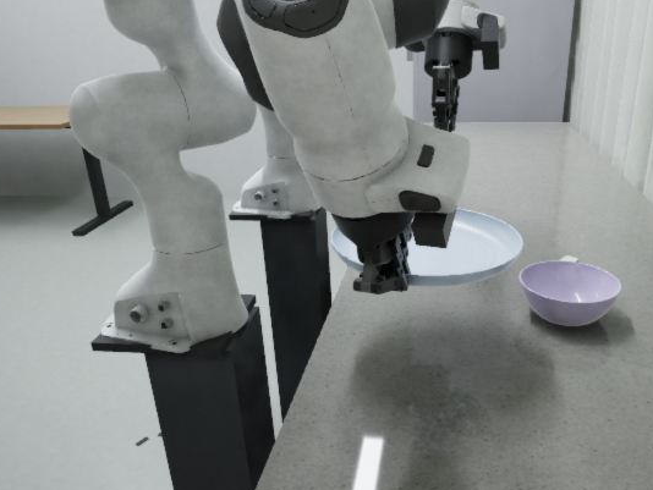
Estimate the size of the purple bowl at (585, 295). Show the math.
True size ≈ 12.8 cm
Edges: (523, 293), (618, 293)
Size in the image = 618 - 523 = 95 px
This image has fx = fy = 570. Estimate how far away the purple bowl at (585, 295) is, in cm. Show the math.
Depth = focal length × true size / size in the image = 570 × 12.8 / 95 = 76.8 cm
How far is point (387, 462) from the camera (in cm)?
56.3
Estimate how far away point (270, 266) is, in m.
1.465
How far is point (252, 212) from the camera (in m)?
1.410
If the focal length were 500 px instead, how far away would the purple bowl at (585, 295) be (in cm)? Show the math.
Depth = focal length × true size / size in the image = 500 × 12.8 / 95 = 67.4 cm
